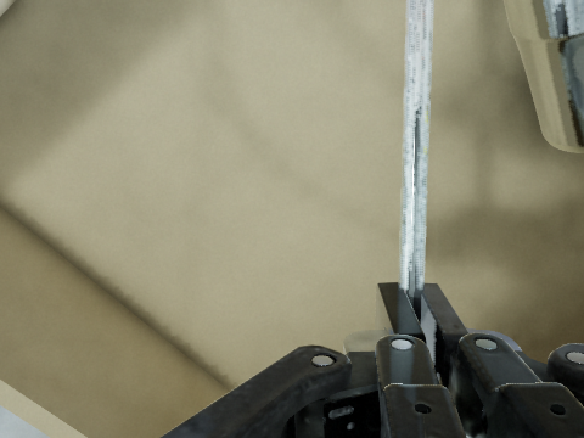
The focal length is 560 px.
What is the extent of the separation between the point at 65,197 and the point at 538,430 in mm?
305

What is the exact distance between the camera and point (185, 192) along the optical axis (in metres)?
0.337

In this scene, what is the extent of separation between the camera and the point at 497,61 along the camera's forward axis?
0.314 meters

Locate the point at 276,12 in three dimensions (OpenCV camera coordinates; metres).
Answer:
(-0.008, -0.110, 0.297)

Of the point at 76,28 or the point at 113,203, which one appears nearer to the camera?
the point at 76,28

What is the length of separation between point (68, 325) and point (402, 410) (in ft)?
0.872

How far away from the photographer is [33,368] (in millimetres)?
275

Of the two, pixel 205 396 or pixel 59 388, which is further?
pixel 205 396

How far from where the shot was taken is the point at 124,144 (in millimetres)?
322

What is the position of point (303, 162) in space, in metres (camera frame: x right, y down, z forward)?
(0.007, -0.034, 0.333)

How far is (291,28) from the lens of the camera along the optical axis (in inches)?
11.85

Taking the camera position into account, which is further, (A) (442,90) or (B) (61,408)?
(A) (442,90)

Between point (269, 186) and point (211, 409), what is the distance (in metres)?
0.244

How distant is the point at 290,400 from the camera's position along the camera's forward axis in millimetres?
103

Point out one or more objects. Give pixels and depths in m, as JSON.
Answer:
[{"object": "straight silver rod", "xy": [410, 237], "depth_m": 0.152}]

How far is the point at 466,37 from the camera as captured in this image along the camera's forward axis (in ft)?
1.009

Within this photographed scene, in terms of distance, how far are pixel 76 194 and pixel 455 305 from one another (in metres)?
0.258

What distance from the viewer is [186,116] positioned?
31.8cm
